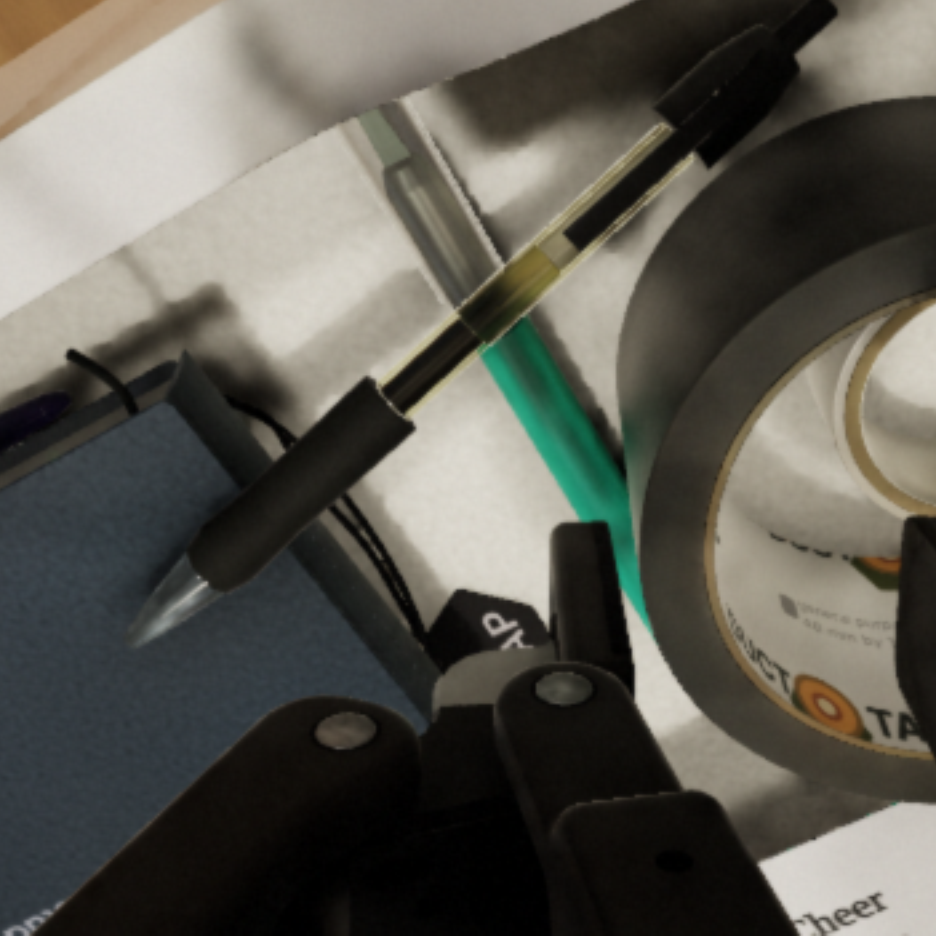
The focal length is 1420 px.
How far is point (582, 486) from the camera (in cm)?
23.7
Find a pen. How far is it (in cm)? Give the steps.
Pixel: (318, 460)
Edge pixels: (127, 644), (830, 0)
Span in pixels = √((830 − 127)² + (644 − 0)²) = 953 px
Actual span ≈ 14.3 cm
Distance from the camera = focal length × actual span ÷ span in pixels = 1420 × 14.3 ÷ 953 = 21.3 cm
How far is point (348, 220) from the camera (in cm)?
22.9
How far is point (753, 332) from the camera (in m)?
0.183
